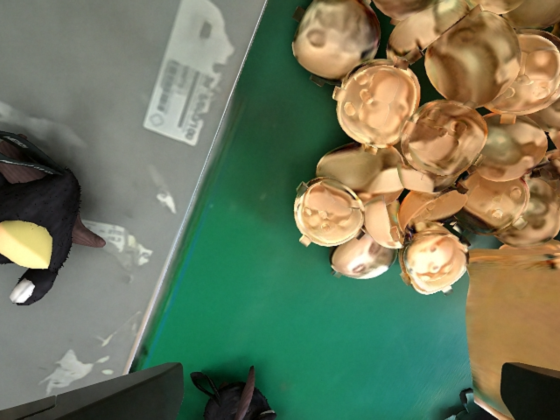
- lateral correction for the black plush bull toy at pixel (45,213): left
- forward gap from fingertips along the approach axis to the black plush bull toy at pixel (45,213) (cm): 9.3
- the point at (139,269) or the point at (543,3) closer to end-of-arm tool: point at (139,269)
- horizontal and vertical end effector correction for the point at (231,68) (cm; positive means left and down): (4.9, -11.1)
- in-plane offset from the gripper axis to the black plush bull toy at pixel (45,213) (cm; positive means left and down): (14.0, -3.2)
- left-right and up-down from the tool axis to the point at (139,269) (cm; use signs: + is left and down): (11.9, 1.4)
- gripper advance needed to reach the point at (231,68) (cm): 12.5
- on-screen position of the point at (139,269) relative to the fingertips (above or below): above
